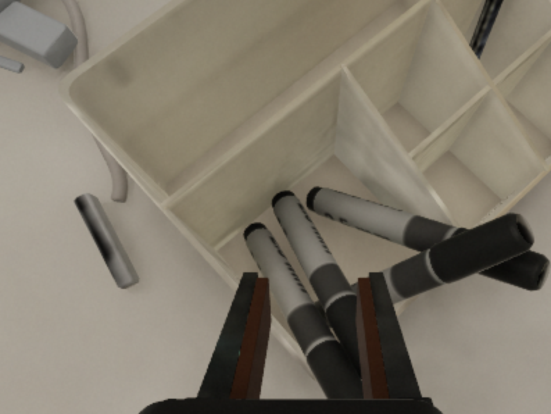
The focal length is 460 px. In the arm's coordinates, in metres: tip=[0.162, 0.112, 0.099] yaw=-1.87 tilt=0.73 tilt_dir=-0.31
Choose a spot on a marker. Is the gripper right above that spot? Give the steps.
Marker: at (278, 267)
Spot straight below the gripper: (314, 320)
Error right in the image ~ -0.020 m
Error up in the image ~ 0.030 m
Image right, in the arm's axes = (cos(yaw), sin(yaw)) = (cos(-1.87), sin(-1.87)) = (-0.295, -0.956)
Image up, in the arm's axes = (-sin(yaw), cos(yaw)) = (0.956, -0.295)
Move = error right * image right + error up * image up = -0.020 * (-0.295, -0.956) + 0.030 * (0.956, -0.295) = (0.035, 0.010) m
Goal = tip + move = (0.162, 0.112) + (0.035, 0.010) = (0.197, 0.122) m
Distance to move = sqrt(0.035**2 + 0.010**2) = 0.036 m
Lined up (within 0.02 m)? 0.036 >= 0.02, so no
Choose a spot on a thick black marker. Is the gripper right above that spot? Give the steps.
Thick black marker: at (451, 253)
Spot straight below the gripper: (314, 320)
Error right in the image ~ 0.059 m
Error up in the image ~ 0.027 m
Image right, in the arm's axes = (cos(yaw), sin(yaw)) = (cos(-1.87), sin(-1.87)) = (-0.295, -0.956)
Image up, in the arm's axes = (-sin(yaw), cos(yaw)) = (0.956, -0.295)
Move = error right * image right + error up * image up = 0.059 * (-0.295, -0.956) + 0.027 * (0.956, -0.295) = (0.008, -0.064) m
Goal = tip + move = (0.162, 0.112) + (0.008, -0.064) = (0.170, 0.048) m
Distance to move = sqrt(0.008**2 + (-0.064)**2) = 0.064 m
Lined up (within 0.02 m)? 0.064 >= 0.02, so no
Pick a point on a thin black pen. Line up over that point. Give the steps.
Thin black pen: at (487, 18)
Spot straight below the gripper: (314, 320)
Error right in the image ~ 0.097 m
Error up in the image ~ 0.168 m
Image right, in the arm's axes = (cos(yaw), sin(yaw)) = (cos(-1.87), sin(-1.87)) = (-0.295, -0.956)
Image up, in the arm's axes = (-sin(yaw), cos(yaw)) = (0.956, -0.295)
Move = error right * image right + error up * image up = 0.097 * (-0.295, -0.956) + 0.168 * (0.956, -0.295) = (0.132, -0.142) m
Goal = tip + move = (0.162, 0.112) + (0.132, -0.142) = (0.294, -0.030) m
Distance to move = sqrt(0.132**2 + (-0.142)**2) = 0.194 m
Lined up to begin with (within 0.02 m)? 0.194 >= 0.02, so no
